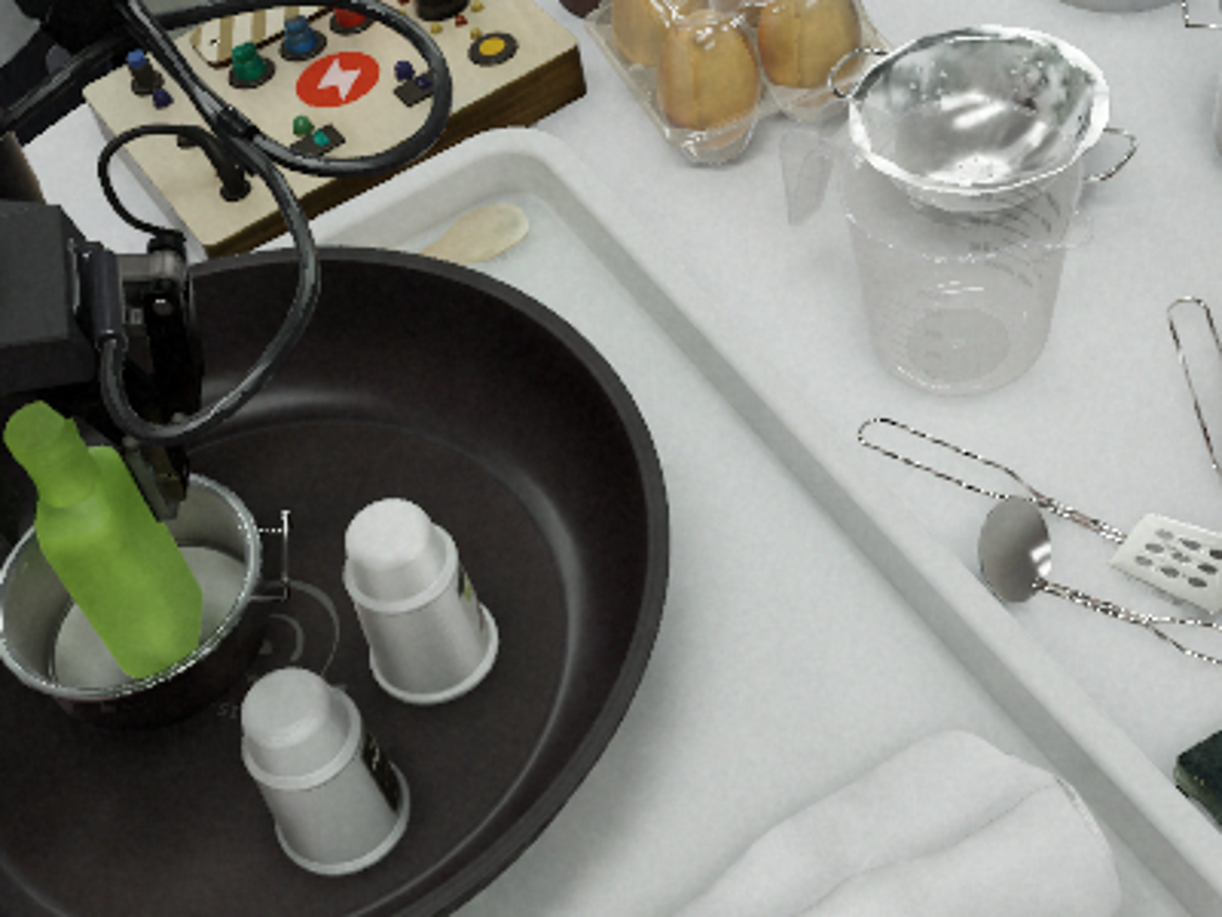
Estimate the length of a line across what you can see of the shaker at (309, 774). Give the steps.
Actual size ≈ 3.8 cm
Edges: (264, 797), (375, 742)
Size in the image = √((375 − 264)² + (797 − 742)²) = 124 px
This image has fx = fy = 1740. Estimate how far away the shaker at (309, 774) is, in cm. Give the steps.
Depth = focal length × actual size ÷ size in the image = 1740 × 3.8 ÷ 124 = 53.3 cm
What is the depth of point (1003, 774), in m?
0.518
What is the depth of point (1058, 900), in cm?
47.8
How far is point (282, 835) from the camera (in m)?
0.579
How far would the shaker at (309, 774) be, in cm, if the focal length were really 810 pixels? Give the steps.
Depth = focal length × actual size ÷ size in the image = 810 × 3.8 ÷ 124 = 24.8 cm
